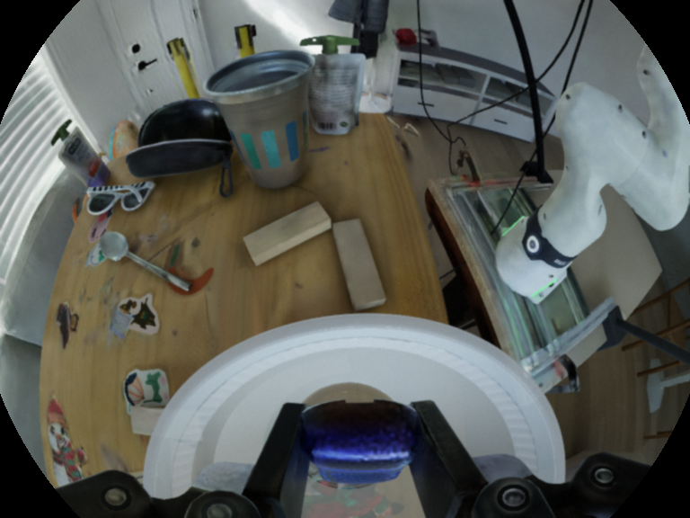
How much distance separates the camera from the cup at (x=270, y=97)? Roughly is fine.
0.15 m.
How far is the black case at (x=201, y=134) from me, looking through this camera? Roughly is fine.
0.28 m.
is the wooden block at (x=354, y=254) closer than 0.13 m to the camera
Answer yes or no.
No.
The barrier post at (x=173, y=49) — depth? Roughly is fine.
0.77 m.
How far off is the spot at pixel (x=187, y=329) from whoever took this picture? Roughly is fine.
0.19 m.
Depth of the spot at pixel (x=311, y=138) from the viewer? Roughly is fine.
0.30 m.
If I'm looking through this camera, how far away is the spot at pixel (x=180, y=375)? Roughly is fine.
0.17 m.
